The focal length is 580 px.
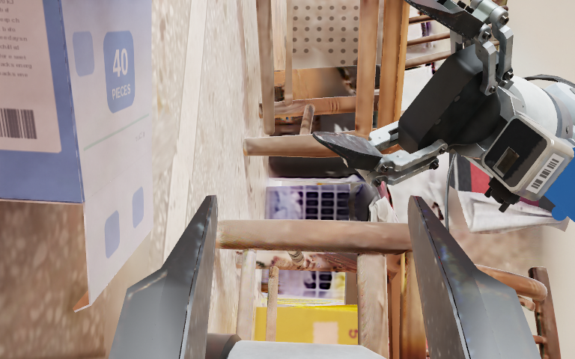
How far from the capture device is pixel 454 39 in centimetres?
37.7

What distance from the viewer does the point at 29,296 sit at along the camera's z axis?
0.346 metres

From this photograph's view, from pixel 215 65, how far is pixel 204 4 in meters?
0.109

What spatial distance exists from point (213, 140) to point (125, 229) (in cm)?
52.6

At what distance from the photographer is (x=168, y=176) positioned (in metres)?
0.633

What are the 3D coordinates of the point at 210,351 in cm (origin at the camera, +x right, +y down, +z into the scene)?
(-6.2, 13.9, 46.9)

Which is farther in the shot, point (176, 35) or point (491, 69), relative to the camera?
point (176, 35)

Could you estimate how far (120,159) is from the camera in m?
0.324

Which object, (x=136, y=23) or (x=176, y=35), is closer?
(x=136, y=23)

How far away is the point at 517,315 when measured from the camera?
0.098 metres

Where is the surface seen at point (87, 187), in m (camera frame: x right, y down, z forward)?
(-0.097, 0.004, 0.280)

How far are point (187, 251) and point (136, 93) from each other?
254 millimetres

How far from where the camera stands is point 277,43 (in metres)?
1.754

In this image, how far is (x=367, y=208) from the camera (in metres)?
1.490

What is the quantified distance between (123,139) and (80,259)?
0.430 feet

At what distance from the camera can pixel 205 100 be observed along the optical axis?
80.3cm

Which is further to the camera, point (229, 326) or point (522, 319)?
point (229, 326)
